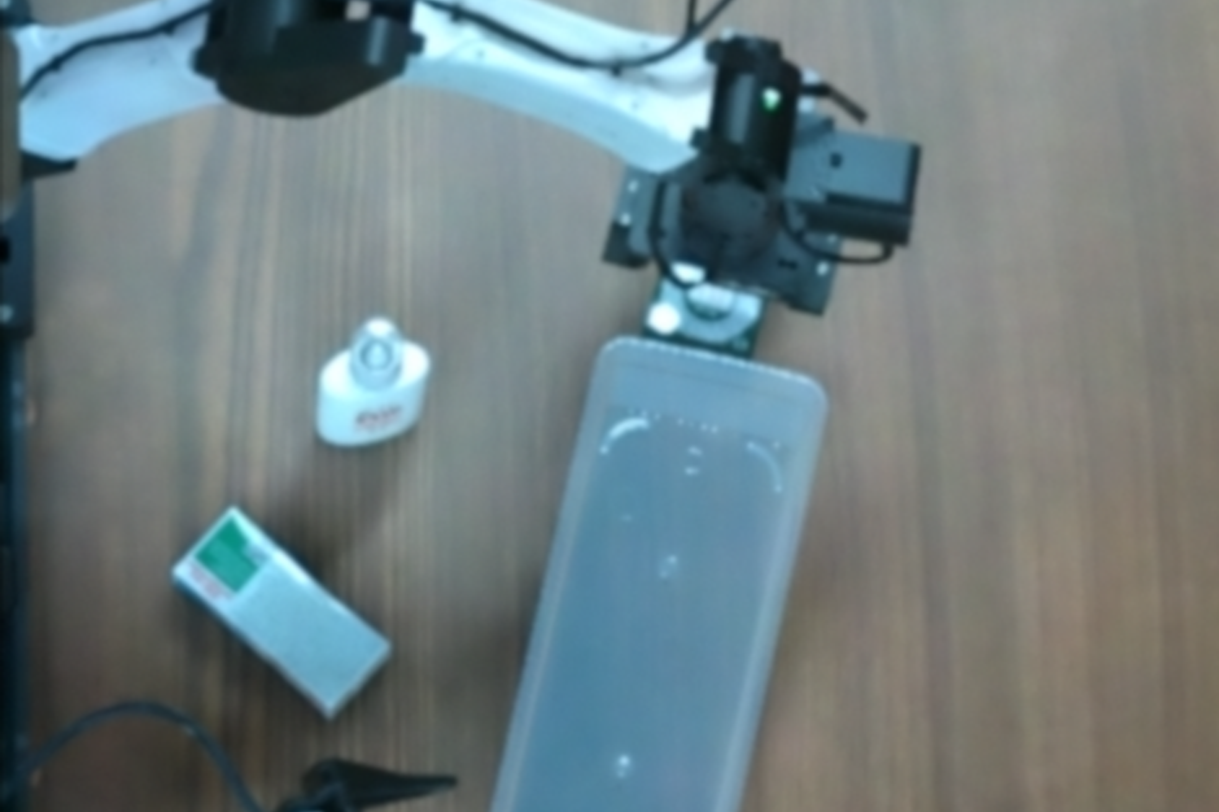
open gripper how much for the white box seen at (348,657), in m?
0.05 m
